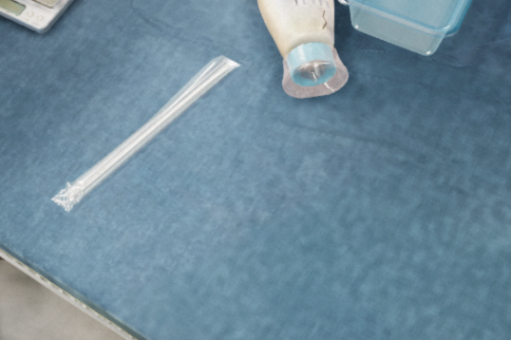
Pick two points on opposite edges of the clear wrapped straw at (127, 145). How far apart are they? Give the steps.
Real size ≈ 20.7 cm
Endpoints: (58, 205), (228, 58)
Size in the image = √((228 − 58)² + (205 − 58)²) = 225 px
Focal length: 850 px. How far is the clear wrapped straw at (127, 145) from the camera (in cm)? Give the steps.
Depth = focal length × real size / size in the image = 850 × 20.7 / 225 = 78.2 cm
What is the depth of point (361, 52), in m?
0.819
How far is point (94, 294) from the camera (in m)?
0.690
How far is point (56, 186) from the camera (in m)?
0.747
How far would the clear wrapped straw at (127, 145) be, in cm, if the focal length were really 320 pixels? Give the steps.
Depth = focal length × real size / size in the image = 320 × 20.7 / 225 = 29.4 cm
